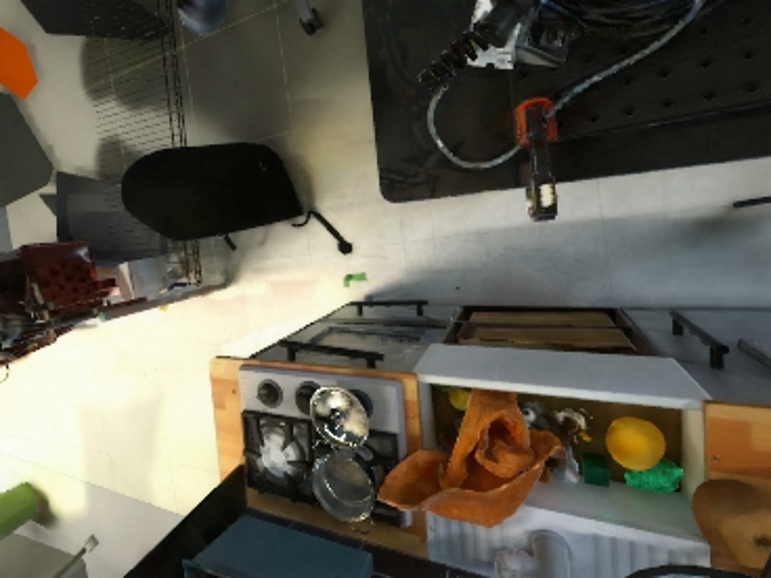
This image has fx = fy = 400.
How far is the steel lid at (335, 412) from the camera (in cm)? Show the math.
True span ~ 10.0 cm
Edges: (314, 391), (364, 441)
Apparent span = sqrt((364 - 314)**2 + (441 - 391)**2) = 71 px
Depth = focal length * true span / apparent span = 400 * 10.0 / 71 = 56.3 cm
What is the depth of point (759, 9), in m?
0.298
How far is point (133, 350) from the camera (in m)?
1.709
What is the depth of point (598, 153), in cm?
35.8
